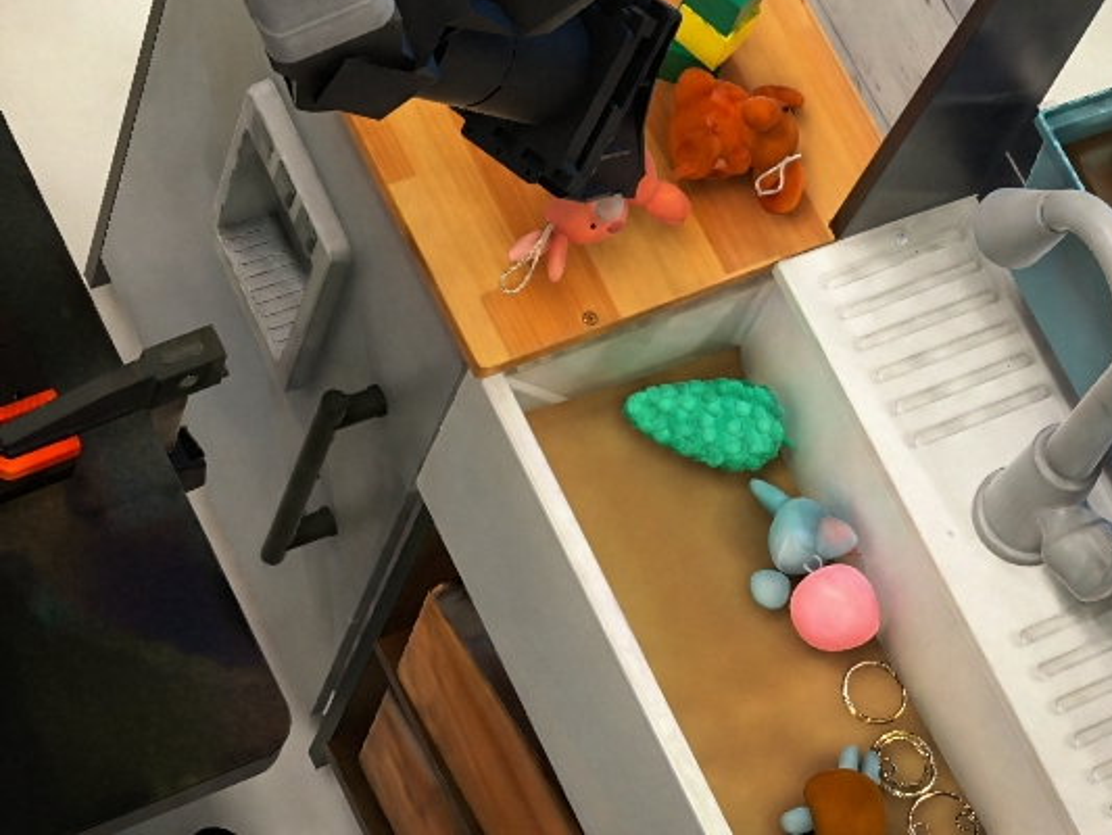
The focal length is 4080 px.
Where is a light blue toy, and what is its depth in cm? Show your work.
Location: (818, 539)
Endpoints: (767, 543), (857, 542)
Size in the image = √((857 − 767)² + (543 − 542)²) = 90 px
True size ≈ 4.5 cm
Distance = focal length × true size / size in the image = 4080 × 4.5 / 90 = 204.0 cm
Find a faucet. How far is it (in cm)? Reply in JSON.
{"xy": [1006, 234], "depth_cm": 185.7}
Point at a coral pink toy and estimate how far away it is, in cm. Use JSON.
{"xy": [603, 216], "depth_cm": 191.3}
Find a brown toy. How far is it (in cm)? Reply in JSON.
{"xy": [714, 113], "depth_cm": 198.5}
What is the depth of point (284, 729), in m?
1.68
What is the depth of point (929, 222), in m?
2.03
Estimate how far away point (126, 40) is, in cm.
262.6
